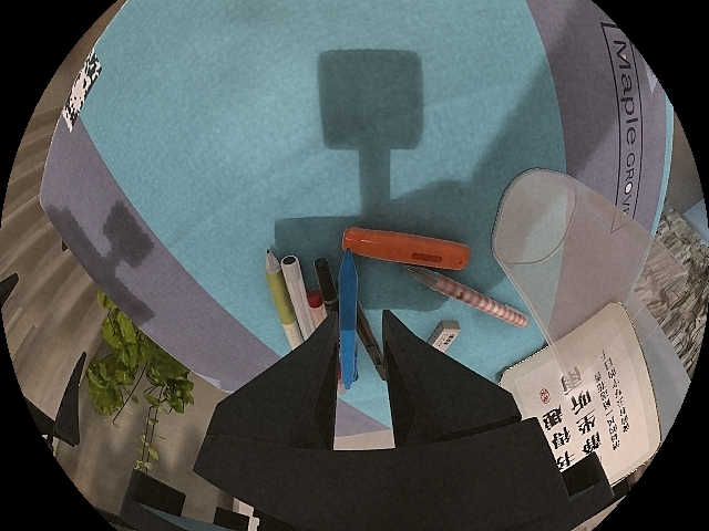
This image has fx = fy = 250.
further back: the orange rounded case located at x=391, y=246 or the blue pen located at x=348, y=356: the blue pen
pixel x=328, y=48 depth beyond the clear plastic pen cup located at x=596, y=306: 2.1 cm
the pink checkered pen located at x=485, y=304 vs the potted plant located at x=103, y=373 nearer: the pink checkered pen
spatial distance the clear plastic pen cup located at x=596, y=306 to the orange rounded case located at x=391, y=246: 9.7 cm
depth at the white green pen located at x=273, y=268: 13.3 cm
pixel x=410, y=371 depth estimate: 6.0 cm
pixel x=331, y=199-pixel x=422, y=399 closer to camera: pixel x=422, y=399
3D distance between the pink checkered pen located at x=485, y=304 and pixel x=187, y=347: 28.5 cm
